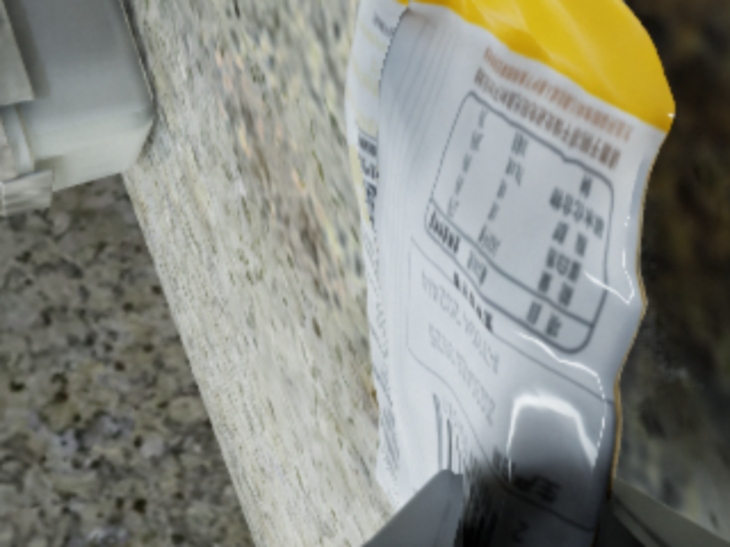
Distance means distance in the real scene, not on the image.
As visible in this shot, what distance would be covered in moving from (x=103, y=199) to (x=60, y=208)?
2.3 centimetres

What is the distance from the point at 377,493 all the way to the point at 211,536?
26.5cm

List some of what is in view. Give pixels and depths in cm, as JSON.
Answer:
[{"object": "food container", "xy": [69, 46], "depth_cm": 43.7}]

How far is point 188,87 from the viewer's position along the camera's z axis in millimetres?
390

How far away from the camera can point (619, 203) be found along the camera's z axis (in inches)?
3.40

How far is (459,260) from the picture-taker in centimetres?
11.0

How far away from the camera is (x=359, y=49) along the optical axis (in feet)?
0.486

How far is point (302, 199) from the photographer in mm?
299

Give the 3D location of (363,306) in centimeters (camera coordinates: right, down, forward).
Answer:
(0.0, 0.9, 27.6)

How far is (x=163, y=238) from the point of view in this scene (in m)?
0.539

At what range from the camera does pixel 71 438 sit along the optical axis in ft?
1.824

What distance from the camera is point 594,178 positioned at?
0.091 meters

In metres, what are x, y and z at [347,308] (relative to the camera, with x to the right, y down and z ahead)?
(-0.004, 0.010, 0.289)

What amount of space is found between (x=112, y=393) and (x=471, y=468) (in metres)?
0.477
